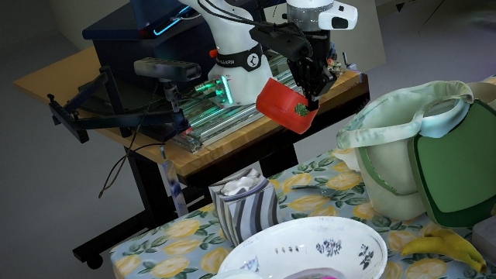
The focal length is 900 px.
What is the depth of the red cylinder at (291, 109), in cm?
177.0
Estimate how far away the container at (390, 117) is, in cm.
179.4
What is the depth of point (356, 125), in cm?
187.6
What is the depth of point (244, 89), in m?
2.36
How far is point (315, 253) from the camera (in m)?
1.81
